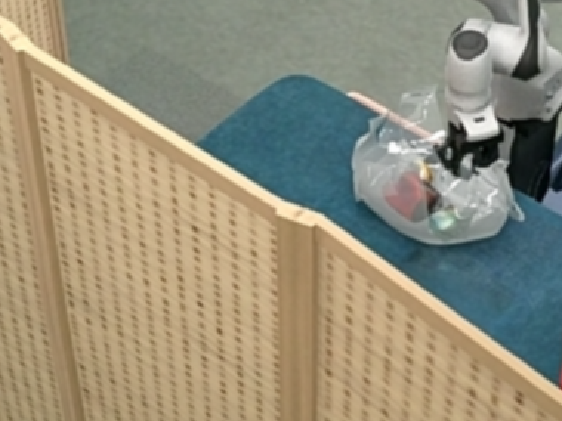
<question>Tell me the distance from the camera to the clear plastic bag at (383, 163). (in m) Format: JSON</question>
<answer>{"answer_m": 3.45}</answer>
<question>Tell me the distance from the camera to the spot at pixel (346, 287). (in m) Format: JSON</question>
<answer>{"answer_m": 2.19}</answer>
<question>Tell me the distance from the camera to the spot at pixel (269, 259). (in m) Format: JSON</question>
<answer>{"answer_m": 2.26}</answer>
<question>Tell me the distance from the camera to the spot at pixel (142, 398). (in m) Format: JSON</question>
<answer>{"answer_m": 2.76}</answer>
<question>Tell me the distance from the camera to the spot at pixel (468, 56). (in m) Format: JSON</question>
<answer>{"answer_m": 3.29}</answer>
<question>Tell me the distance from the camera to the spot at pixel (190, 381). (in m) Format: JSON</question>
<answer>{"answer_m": 2.62}</answer>
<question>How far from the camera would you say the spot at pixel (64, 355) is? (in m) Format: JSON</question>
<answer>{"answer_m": 2.84}</answer>
